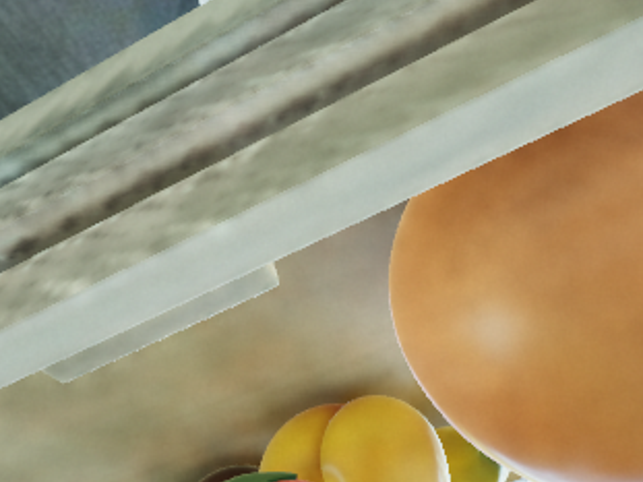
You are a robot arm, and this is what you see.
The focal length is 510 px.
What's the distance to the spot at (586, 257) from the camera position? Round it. Depth: 7 centimeters.
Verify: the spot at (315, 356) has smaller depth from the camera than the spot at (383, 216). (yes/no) no
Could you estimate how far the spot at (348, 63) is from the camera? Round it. I'd estimate 6 centimeters.
